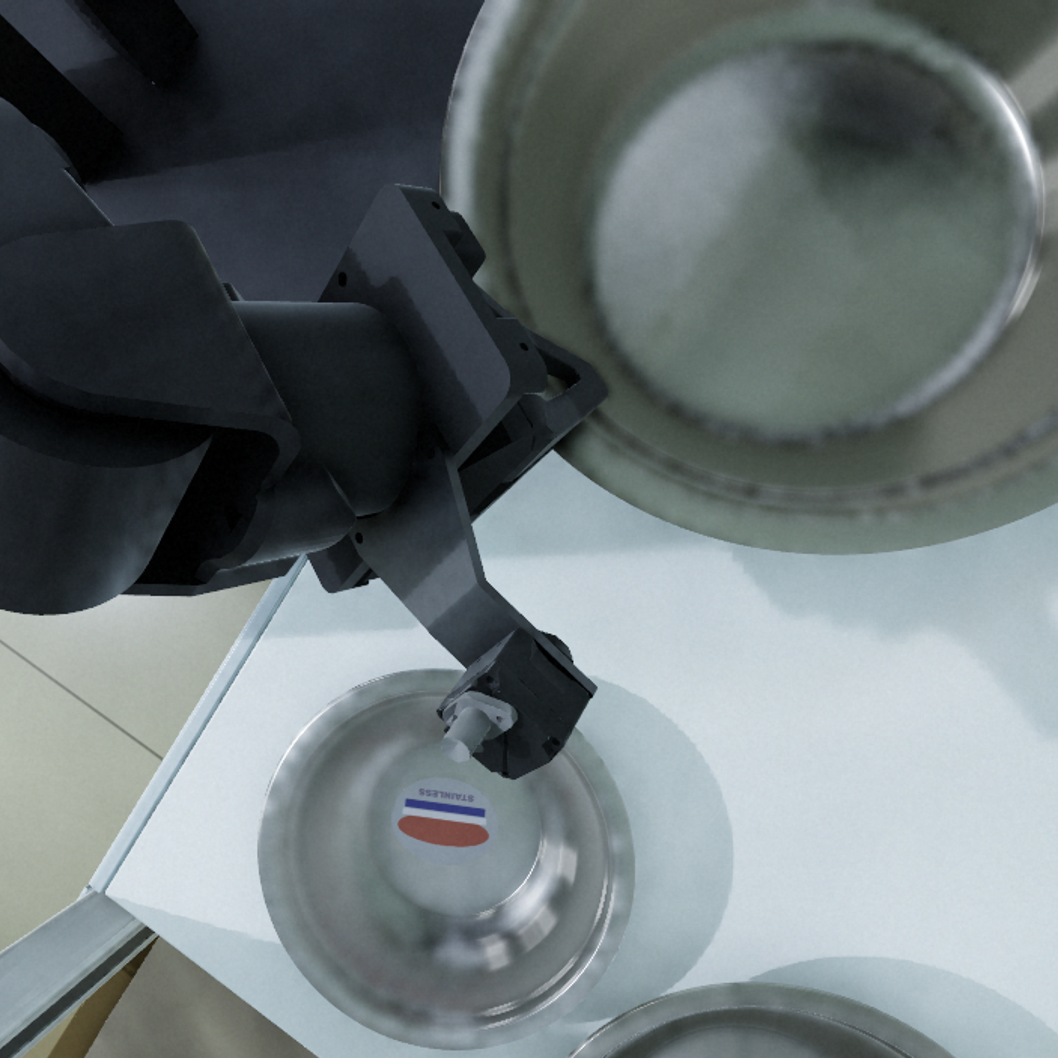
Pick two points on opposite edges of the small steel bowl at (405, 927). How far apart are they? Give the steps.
Actual size ≈ 17.0 cm
Edges: (272, 775), (616, 952)
Apparent size = sqrt((616 - 272)^2 + (952 - 775)^2) = 387 px
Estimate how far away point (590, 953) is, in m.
0.373
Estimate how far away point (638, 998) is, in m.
0.417
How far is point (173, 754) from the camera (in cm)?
45.8
